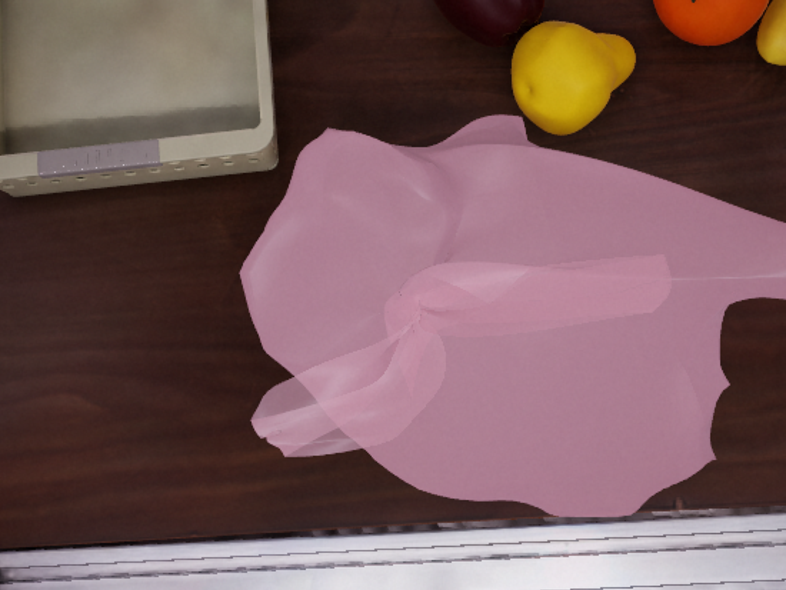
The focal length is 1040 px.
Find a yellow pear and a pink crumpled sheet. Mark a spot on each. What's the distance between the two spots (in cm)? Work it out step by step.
Yellow pear: at (555, 76), depth ≈ 62.8 cm
Pink crumpled sheet: at (553, 373), depth ≈ 54.1 cm
Difference across the image ≈ 17.8 cm
Depth difference = 62.8 − 54.1 = 8.7 cm
Total distance = √(difference across the image² + depth difference²) = √(17.8² + 8.7²) = 19.8 cm
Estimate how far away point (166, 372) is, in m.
0.674
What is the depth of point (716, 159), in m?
0.677
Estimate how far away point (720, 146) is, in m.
0.678
